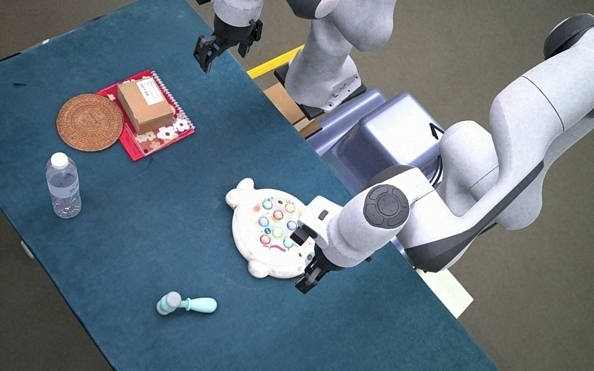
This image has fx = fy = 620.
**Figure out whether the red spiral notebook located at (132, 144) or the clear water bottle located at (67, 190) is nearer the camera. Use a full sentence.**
From the camera's viewpoint, the closer of the clear water bottle located at (67, 190) and the red spiral notebook located at (132, 144) is the clear water bottle.

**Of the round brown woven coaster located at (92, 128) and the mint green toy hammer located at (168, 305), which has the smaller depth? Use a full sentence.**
Between the round brown woven coaster located at (92, 128) and the mint green toy hammer located at (168, 305), the lens is nearest to the mint green toy hammer.

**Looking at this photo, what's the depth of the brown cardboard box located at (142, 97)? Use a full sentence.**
Relative to the camera, the brown cardboard box located at (142, 97) sits at a depth of 1.50 m.

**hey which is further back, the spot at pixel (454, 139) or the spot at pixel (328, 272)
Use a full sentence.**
When the spot at pixel (454, 139) and the spot at pixel (328, 272) are compared by camera distance, the farther is the spot at pixel (328, 272).

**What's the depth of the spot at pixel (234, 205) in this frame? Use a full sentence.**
Relative to the camera, the spot at pixel (234, 205) sits at a depth of 1.47 m.

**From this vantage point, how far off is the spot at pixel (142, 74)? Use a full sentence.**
In this image, the depth of the spot at pixel (142, 74) is roughly 1.59 m.

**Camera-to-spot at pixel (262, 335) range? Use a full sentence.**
Along the camera's viewing axis, the spot at pixel (262, 335) is 1.39 m out.

